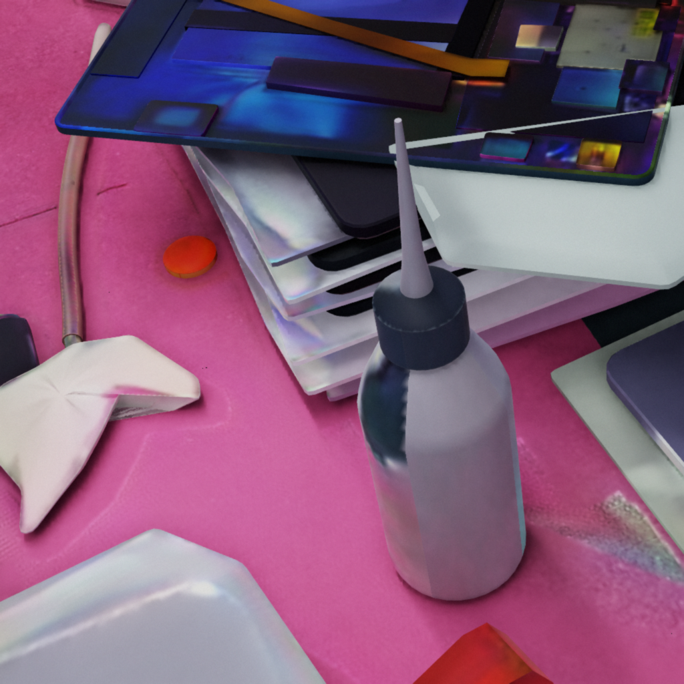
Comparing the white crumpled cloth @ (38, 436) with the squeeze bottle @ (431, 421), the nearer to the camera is the squeeze bottle.
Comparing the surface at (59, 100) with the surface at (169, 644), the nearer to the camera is the surface at (169, 644).
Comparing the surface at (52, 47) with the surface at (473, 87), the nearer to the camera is the surface at (473, 87).
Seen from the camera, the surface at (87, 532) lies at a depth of 57 centimeters.
